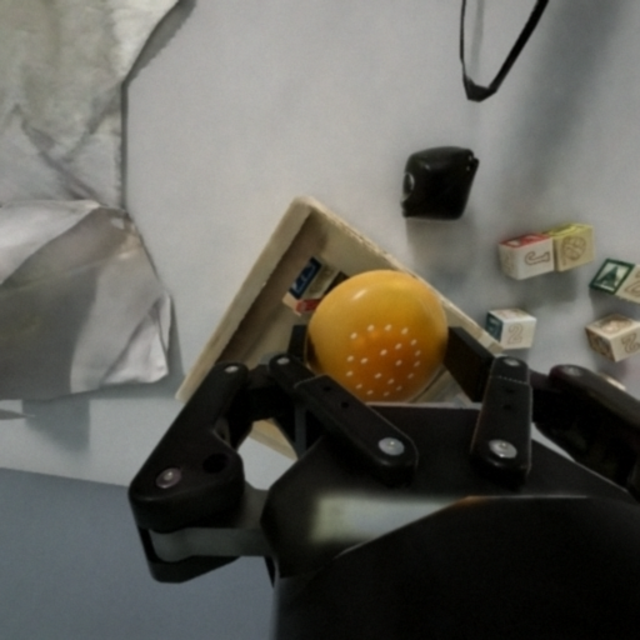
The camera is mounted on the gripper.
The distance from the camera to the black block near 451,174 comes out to 22.3 centimeters.
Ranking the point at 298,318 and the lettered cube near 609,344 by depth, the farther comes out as the lettered cube near 609,344.
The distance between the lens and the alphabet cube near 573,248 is 26.1 centimeters.
